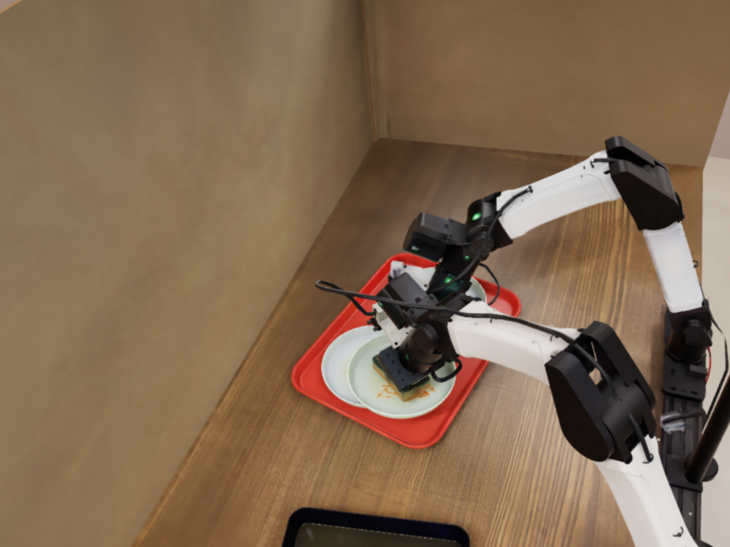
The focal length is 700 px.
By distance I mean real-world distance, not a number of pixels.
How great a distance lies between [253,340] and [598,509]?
2.227 ft

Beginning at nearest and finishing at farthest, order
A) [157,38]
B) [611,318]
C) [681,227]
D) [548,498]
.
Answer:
[157,38], [681,227], [548,498], [611,318]

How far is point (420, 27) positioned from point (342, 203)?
0.444 meters

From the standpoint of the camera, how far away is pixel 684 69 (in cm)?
152.8

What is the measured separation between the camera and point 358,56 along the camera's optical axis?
159.5 centimetres

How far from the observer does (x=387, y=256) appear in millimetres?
1506

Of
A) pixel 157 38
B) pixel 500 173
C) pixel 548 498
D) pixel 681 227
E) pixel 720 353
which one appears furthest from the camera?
pixel 720 353

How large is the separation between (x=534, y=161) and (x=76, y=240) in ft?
3.914

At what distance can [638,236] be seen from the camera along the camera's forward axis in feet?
4.951

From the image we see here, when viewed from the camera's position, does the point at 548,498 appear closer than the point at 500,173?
Yes

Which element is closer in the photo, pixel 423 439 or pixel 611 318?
pixel 423 439

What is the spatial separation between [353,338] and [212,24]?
61.3 centimetres

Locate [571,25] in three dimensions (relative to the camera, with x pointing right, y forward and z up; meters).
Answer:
(0.455, 1.522, 0.547)

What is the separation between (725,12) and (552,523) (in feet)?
3.603

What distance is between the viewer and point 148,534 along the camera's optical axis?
3.580 feet

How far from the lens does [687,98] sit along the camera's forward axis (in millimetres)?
1569

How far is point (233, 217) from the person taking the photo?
118.3 centimetres

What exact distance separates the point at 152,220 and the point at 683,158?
4.225ft

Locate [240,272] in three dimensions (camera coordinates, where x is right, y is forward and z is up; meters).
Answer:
(-0.219, 1.248, 0.003)

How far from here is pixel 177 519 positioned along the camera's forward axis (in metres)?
1.106

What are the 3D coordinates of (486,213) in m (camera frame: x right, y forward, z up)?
(0.188, 1.084, 0.094)

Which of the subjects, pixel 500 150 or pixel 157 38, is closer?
pixel 157 38

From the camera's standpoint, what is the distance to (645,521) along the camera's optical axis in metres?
0.793
